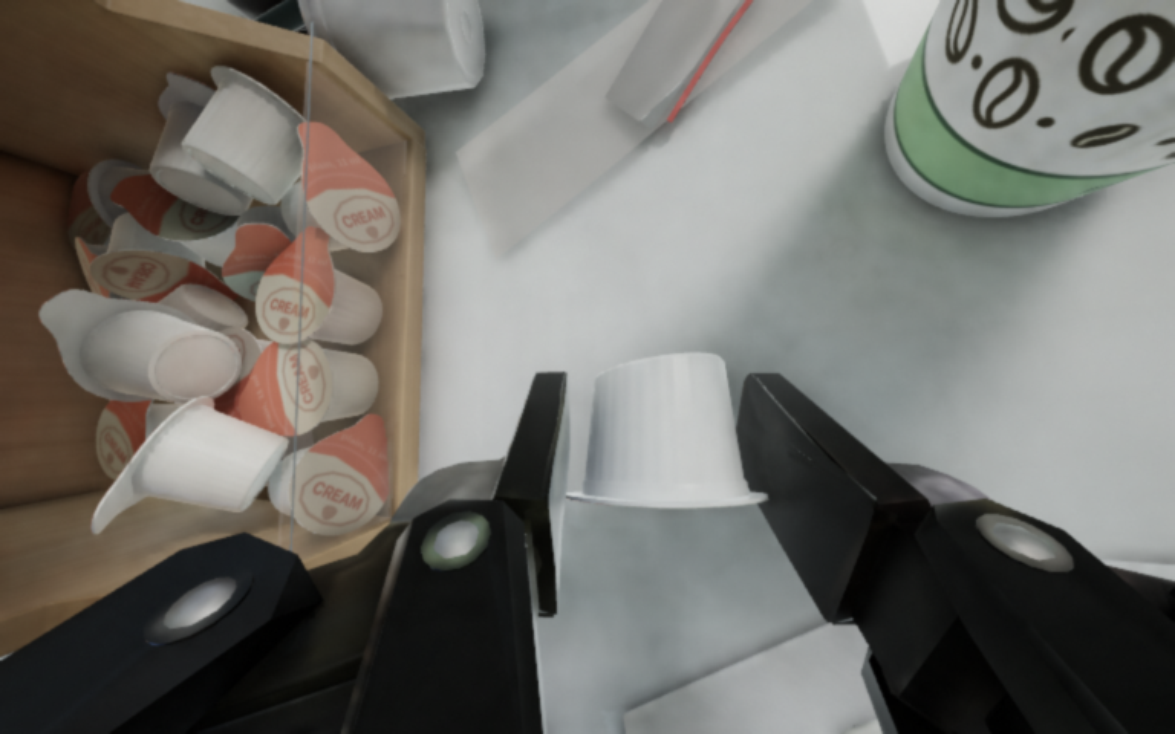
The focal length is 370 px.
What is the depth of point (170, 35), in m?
0.107
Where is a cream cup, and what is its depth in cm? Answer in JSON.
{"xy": [233, 477], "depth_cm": 11.3}
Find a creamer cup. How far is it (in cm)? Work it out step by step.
Location: (683, 418)
Edges: (667, 354), (667, 509)
Apparent size = 509 − 354 = 155 px
True size ≈ 2.6 cm
Depth = focal length × true size / apparent size = 370 × 2.6 / 155 = 6.2 cm
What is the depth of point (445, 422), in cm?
15.2
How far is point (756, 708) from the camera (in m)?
0.112
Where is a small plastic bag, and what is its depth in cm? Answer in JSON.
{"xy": [600, 103], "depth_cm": 13.3}
